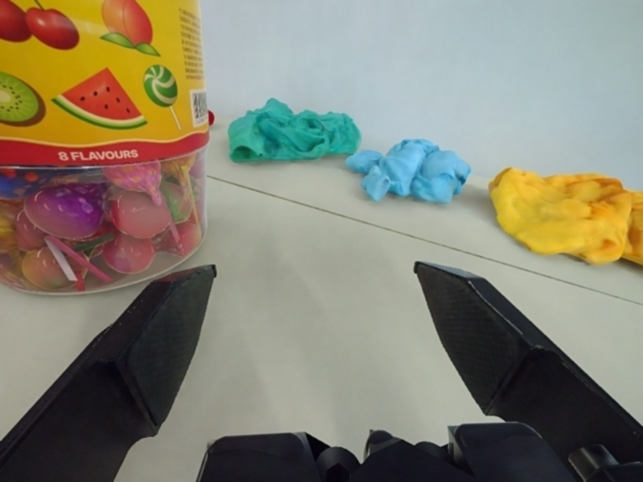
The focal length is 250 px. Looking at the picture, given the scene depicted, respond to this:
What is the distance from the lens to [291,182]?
1.207ft

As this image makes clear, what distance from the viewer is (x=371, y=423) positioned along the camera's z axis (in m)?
0.117

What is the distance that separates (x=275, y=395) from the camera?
0.121m

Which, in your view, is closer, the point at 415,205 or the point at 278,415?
the point at 278,415

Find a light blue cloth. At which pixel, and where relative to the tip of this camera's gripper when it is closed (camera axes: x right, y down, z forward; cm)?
(395, 173), offset (11.3, -11.3, 27.0)

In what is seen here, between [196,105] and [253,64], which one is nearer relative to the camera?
[196,105]

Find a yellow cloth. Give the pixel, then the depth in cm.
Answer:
(550, 207), 31.2 cm

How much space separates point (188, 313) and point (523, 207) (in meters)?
0.427

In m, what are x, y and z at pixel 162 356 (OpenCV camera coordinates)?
(-0.040, 0.029, 0.063)

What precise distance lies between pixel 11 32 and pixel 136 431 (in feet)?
0.432

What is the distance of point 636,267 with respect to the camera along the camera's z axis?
31.2cm

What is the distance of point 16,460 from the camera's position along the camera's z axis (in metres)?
0.036

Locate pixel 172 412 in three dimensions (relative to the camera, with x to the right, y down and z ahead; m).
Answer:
(-0.065, 0.075, 0.108)

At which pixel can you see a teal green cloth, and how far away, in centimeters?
(275, 138), 41.7 centimeters

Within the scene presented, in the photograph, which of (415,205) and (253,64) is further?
(253,64)

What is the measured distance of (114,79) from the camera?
0.104m

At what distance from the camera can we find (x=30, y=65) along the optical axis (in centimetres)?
8.8

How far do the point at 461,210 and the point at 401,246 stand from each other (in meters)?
0.188

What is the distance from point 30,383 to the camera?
0.356 feet
